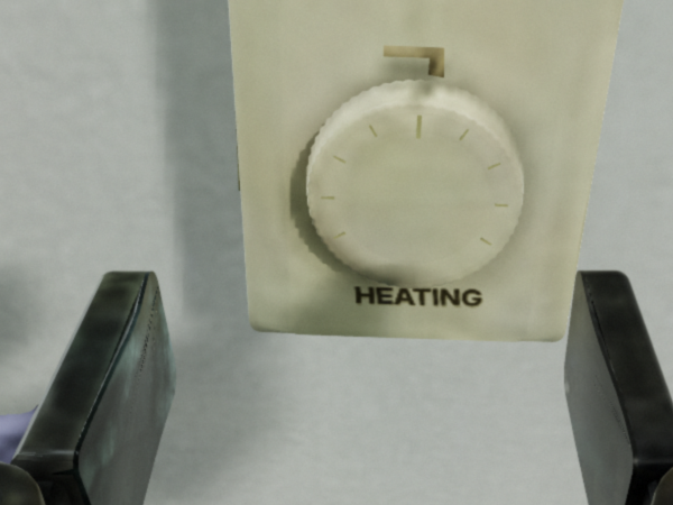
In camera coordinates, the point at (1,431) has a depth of 10.3cm.
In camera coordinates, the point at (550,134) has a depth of 16.6cm.
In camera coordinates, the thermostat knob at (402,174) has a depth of 16.5cm.
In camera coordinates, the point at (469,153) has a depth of 16.2cm.
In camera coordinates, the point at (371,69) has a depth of 16.2cm.
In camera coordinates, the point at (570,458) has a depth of 26.7cm.
